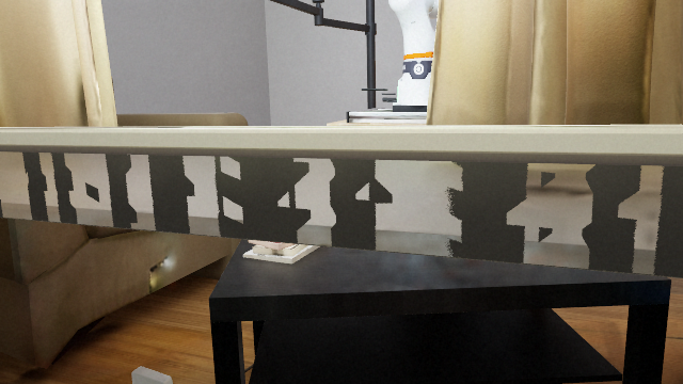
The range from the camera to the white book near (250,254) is 119 cm.
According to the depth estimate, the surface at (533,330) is 130 cm from the camera.
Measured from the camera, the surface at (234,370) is 99 cm away.
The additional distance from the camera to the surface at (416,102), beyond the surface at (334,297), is 65 cm.
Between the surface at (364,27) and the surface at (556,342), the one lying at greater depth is the surface at (364,27).
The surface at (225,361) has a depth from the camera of 99 cm.
